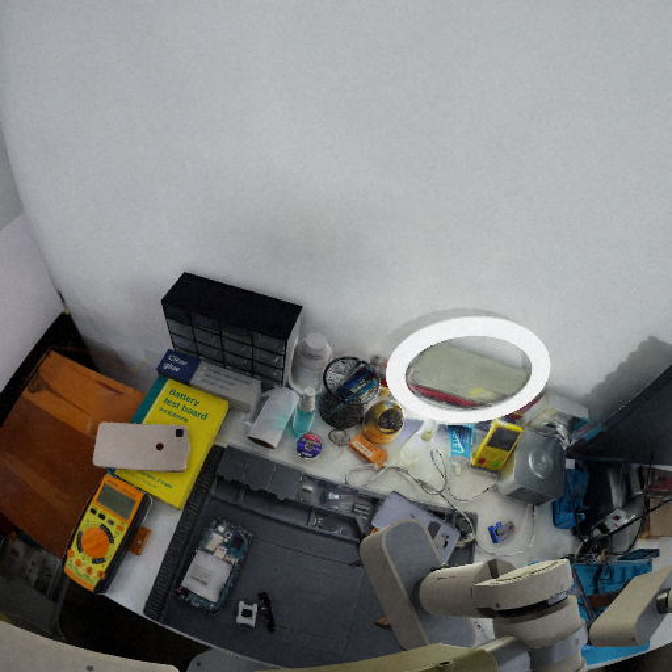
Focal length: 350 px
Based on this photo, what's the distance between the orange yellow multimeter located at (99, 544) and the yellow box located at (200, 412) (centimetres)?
27.2
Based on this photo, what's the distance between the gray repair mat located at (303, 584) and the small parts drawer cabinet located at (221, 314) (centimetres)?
42.4
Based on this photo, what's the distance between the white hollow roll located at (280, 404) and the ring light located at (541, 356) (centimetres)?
42.4
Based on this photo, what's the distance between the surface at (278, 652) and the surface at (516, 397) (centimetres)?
55.8
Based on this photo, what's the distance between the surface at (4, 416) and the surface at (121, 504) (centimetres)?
56.6
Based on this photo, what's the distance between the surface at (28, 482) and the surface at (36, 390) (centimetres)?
23.4
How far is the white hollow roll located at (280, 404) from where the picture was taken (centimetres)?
57.0
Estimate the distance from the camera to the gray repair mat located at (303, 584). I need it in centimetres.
41.1
